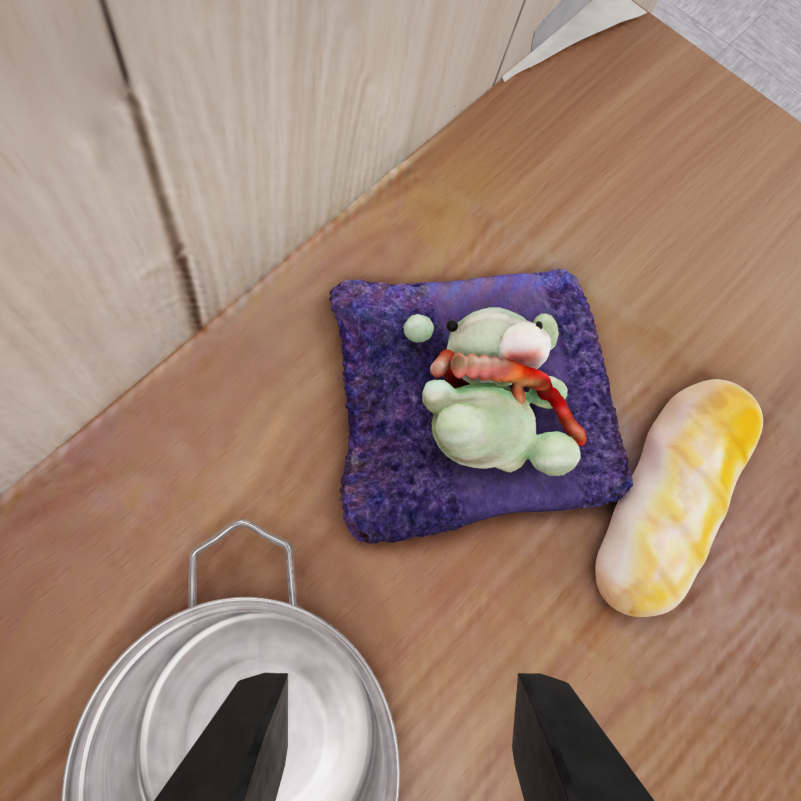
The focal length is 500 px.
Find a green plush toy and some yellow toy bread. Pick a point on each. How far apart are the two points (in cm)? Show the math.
Green plush toy: pixel (489, 363), depth ≈ 16.2 cm
Yellow toy bread: pixel (661, 536), depth ≈ 17.4 cm
Gap in the image plane ≈ 8.5 cm
Depth gap = 17.4 − 16.2 = 1.2 cm
Total distance = √(gap in the image plane² + depth gap²) = √(8.5² + 1.2²) = 8.6 cm
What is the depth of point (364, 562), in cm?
19.6
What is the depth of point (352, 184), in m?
0.23
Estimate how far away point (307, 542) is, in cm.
19.7
